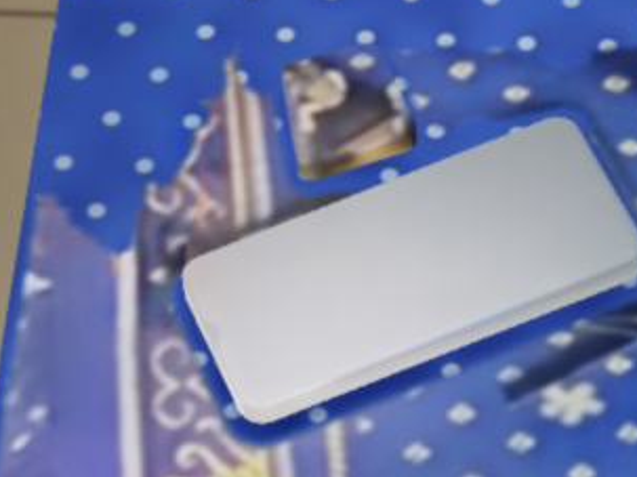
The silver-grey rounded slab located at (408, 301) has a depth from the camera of 1.64m.
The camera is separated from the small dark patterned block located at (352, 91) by 1.70m.
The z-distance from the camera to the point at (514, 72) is 1.71m.
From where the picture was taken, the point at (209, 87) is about 1.71m away.
